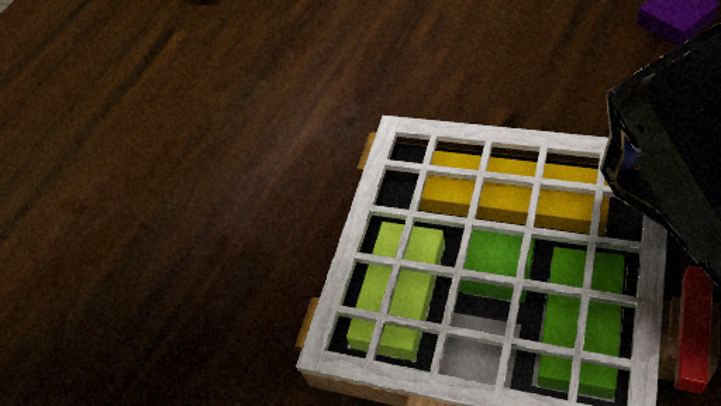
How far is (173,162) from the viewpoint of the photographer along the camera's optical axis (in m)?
0.376

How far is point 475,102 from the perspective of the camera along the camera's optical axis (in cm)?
36.3

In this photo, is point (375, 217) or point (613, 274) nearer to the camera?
point (613, 274)

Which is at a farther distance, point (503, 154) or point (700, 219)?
point (503, 154)

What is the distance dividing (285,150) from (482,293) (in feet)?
0.430

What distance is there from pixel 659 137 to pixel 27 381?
0.915ft

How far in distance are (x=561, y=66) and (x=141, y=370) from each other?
0.815 feet

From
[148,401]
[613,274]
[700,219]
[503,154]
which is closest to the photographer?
[700,219]

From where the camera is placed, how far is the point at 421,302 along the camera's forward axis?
0.942 ft

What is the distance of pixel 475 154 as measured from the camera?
333mm

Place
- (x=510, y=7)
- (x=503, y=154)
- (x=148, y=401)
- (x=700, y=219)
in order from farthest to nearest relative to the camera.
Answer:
(x=510, y=7)
(x=503, y=154)
(x=148, y=401)
(x=700, y=219)

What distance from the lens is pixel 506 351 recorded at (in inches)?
10.34

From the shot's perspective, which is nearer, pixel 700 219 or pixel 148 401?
pixel 700 219

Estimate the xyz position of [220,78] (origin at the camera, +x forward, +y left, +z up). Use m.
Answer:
(0.406, 0.079, 0.071)

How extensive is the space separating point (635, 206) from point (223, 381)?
177 millimetres

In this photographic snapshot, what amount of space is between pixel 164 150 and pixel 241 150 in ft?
0.144

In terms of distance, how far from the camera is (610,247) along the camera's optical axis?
0.925ft

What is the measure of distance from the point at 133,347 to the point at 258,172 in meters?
0.103

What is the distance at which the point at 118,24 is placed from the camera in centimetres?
45.2

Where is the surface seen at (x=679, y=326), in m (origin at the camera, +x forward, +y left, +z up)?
(0.253, -0.113, -0.043)

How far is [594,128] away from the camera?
34.0 cm

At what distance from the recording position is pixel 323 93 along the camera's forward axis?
15.16 inches

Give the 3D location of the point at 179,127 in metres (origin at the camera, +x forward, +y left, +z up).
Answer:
(0.390, 0.098, 0.041)
